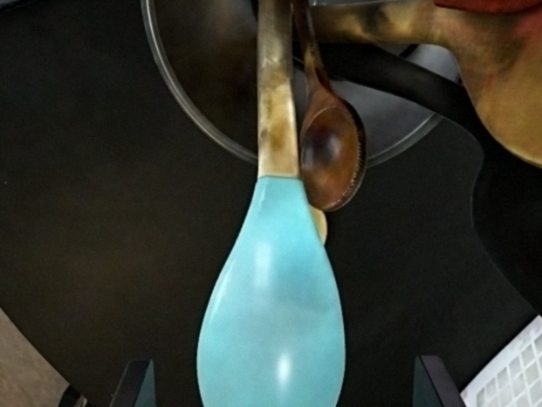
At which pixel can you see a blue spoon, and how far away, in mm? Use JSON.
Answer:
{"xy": [287, 398], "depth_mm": 206}

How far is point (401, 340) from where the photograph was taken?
0.48 meters

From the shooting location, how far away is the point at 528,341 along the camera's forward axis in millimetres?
433

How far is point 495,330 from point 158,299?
11.33 inches

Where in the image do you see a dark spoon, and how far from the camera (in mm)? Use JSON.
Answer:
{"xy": [327, 155], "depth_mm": 252}

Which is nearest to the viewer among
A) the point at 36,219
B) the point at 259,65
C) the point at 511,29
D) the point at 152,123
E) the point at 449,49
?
the point at 511,29

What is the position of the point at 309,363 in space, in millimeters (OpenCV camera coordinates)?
(14, 58, 208)

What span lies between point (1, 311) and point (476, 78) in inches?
68.03

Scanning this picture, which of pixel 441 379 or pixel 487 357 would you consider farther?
pixel 487 357

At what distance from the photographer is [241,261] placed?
0.21 m

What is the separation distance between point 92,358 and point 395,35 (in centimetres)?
46.0

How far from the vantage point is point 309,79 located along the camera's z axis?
10.50 inches

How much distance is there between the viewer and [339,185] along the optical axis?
9.33 inches

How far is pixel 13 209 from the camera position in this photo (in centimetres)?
50.9

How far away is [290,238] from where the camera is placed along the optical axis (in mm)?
218

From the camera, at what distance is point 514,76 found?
0.17 meters

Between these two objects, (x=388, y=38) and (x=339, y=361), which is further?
(x=388, y=38)

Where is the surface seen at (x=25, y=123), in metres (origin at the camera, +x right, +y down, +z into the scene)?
(-0.202, -0.066, 0.468)

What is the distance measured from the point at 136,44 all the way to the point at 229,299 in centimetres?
27.2
